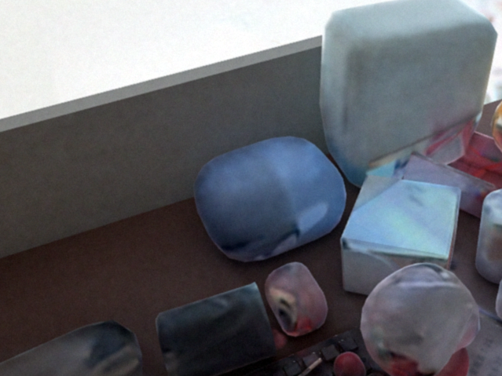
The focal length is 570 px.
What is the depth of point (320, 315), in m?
0.554
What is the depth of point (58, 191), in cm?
67.1
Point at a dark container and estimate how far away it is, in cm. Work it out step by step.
Pixel: (189, 358)
Edges: (161, 353), (267, 318)
Size in pixels = sqrt((267 - 161)^2 + (353 - 318)^2) = 112 px
Actual size ≈ 9.5 cm
Depth = focal length * actual size / size in pixels = 570 * 9.5 / 112 = 48.3 cm
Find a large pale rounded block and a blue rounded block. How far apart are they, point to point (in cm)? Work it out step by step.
Large pale rounded block: pixel (428, 89), depth ≈ 65.1 cm
Blue rounded block: pixel (294, 206), depth ≈ 61.7 cm
Offset across the image ≈ 20.3 cm
Depth offset = 65.1 - 61.7 = 3.4 cm
Total distance = sqrt(offset across the image^2 + depth offset^2) = sqrt(20.3^2 + 3.4^2) = 20.6 cm
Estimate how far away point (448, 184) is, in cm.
69.5
